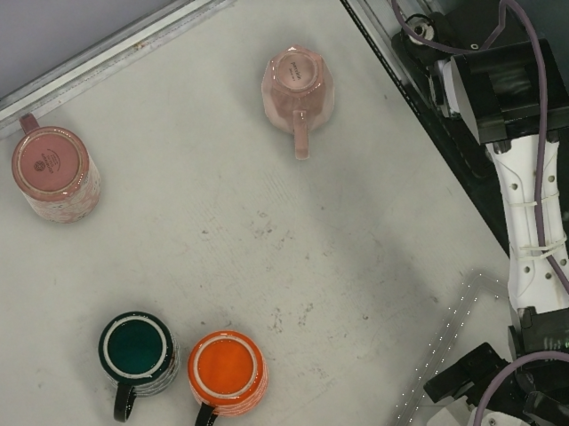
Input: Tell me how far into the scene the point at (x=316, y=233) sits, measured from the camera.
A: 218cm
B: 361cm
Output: A: 218cm
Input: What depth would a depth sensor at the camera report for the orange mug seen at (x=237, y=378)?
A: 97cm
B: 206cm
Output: B: 206cm
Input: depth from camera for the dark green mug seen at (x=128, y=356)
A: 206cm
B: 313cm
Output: A: 206cm
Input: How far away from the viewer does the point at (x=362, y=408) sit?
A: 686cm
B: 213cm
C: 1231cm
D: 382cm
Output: B: 213cm
